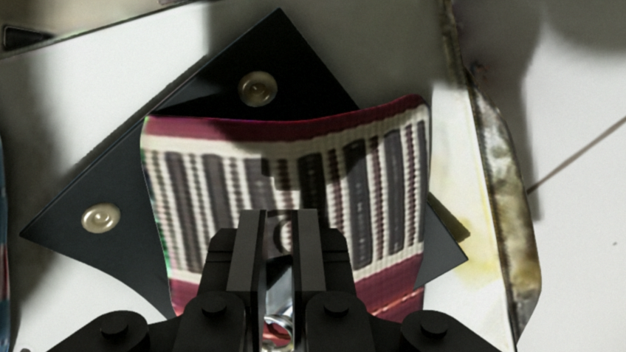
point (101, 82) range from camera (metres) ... 0.202
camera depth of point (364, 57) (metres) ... 0.204
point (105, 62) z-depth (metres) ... 0.199
